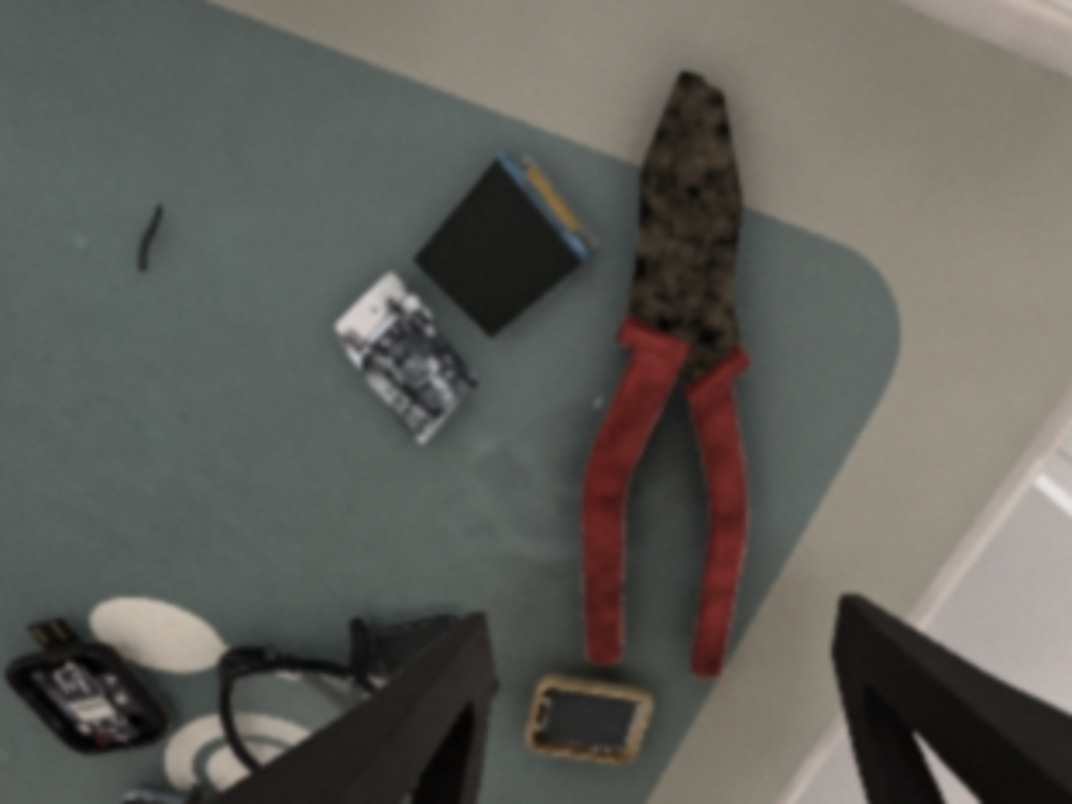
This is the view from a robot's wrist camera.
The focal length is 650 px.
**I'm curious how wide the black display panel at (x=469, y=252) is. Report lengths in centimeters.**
3.8 cm

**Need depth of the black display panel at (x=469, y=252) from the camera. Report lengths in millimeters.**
163 mm

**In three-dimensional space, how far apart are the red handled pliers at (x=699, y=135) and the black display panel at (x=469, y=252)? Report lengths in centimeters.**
6.2 cm

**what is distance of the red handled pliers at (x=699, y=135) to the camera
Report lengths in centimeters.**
14.4 cm

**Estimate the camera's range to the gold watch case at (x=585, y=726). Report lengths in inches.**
9.2 in

